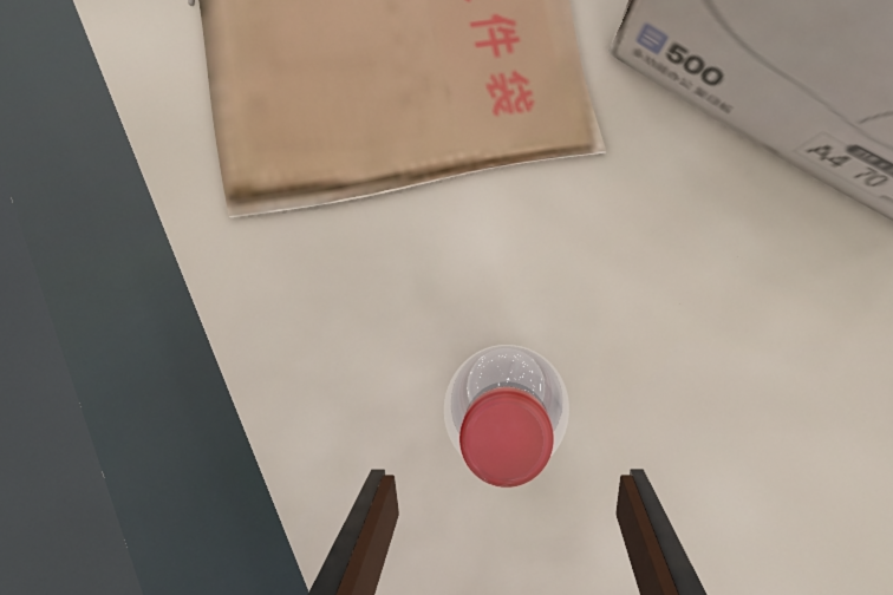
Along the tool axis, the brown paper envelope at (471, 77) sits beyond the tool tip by 345 mm.
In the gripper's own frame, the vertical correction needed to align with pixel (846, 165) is 84 mm up.
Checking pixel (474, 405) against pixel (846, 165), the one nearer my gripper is pixel (474, 405).
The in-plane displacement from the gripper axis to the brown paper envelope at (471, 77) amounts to 34 mm left and 161 mm up.
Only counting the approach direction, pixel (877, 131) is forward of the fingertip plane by 238 mm.
